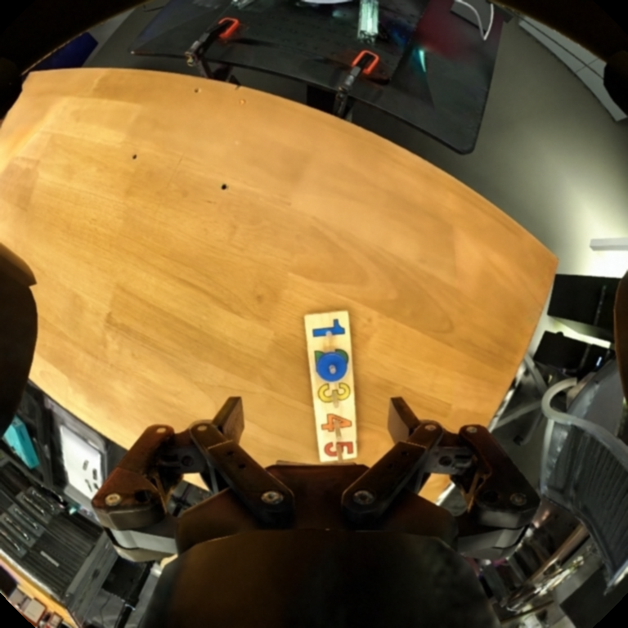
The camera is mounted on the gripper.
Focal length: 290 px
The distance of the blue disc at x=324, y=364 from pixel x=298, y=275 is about 11cm.
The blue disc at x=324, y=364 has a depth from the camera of 35cm.
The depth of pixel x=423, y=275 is 36cm.
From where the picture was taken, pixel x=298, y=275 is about 35cm away.
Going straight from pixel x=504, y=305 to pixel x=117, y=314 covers 57cm.
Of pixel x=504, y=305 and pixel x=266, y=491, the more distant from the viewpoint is pixel x=504, y=305.
